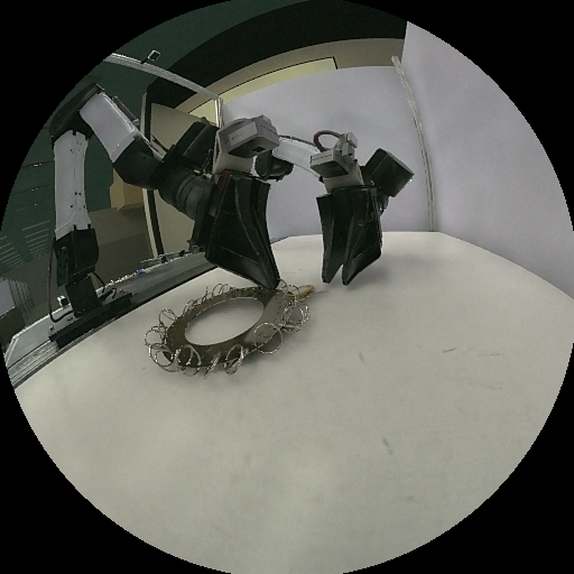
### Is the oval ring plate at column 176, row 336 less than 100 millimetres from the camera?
no

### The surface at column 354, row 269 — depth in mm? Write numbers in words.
two hundred fifty millimetres

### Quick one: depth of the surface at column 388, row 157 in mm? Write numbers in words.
two hundred thirty-seven millimetres

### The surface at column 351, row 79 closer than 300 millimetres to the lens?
no

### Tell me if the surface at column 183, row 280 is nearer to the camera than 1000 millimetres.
yes

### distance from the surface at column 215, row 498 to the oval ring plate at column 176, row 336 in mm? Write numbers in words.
one hundred fifty-six millimetres

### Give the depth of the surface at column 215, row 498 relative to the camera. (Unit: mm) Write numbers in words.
forty-six millimetres

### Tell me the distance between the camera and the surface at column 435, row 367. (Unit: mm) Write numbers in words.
ninety-eight millimetres

